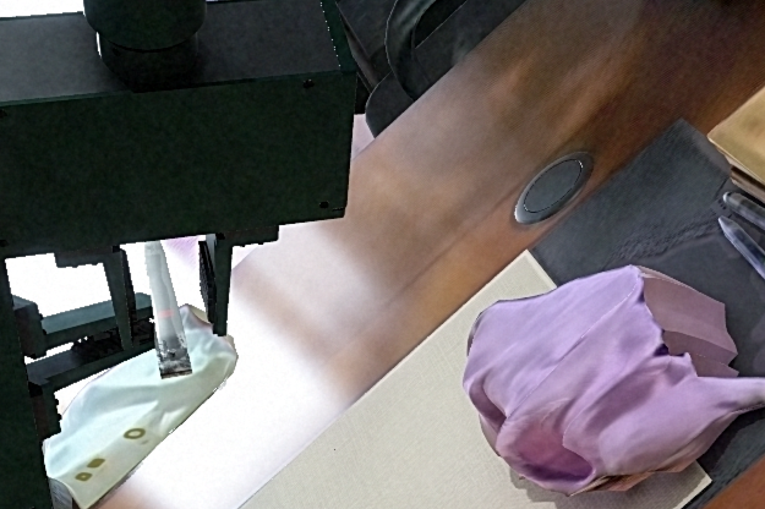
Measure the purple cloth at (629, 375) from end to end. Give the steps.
Real size ≈ 12.9 cm
Edges: (479, 418), (735, 346)
Size in the image = √((735 - 479)² + (418 - 346)²) = 266 px
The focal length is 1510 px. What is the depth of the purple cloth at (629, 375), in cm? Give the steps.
Depth = focal length · real size / size in the image = 1510 · 12.9 / 266 = 73.2 cm
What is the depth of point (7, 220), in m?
0.592
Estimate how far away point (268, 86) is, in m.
0.570
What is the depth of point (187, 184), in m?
0.604
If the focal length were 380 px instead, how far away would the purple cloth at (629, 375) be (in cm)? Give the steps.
Depth = focal length · real size / size in the image = 380 · 12.9 / 266 = 18.4 cm
